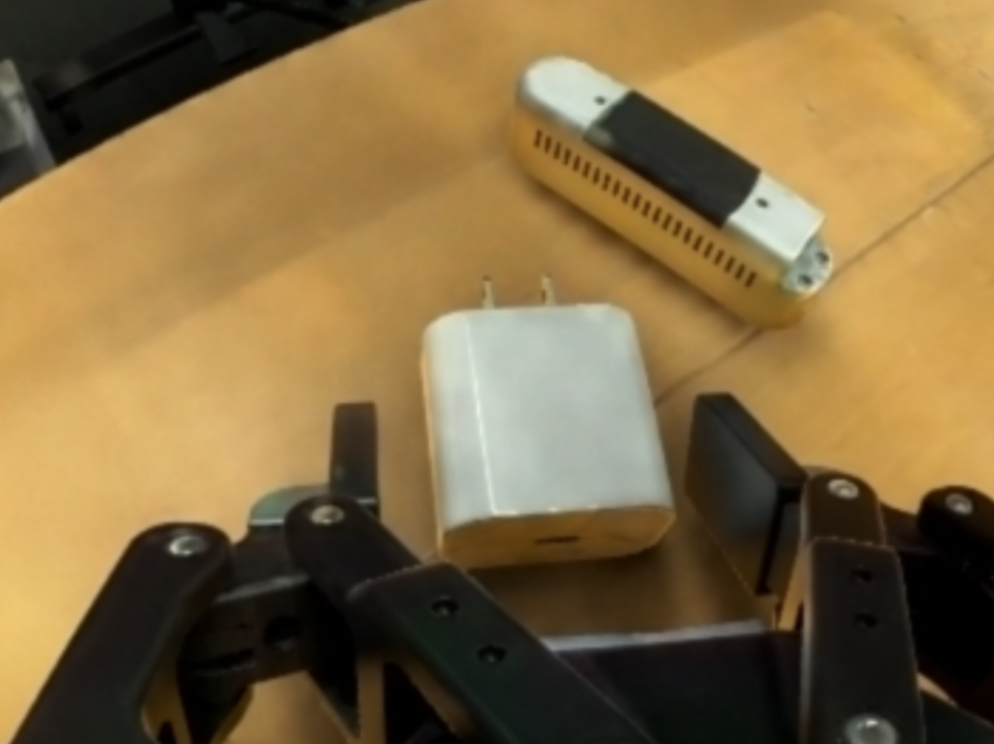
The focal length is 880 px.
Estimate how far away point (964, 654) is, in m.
0.116
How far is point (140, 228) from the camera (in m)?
0.203
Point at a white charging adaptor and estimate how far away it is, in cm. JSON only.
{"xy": [583, 481], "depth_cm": 14.8}
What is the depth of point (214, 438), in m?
0.180
